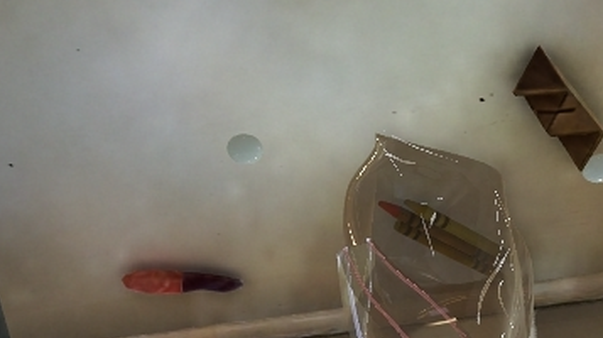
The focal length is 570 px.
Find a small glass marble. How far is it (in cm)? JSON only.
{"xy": [244, 147], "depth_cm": 29.6}
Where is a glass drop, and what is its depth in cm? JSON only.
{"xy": [595, 169], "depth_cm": 30.9}
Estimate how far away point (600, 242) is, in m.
0.355
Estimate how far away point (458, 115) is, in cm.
29.6
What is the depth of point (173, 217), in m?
0.336
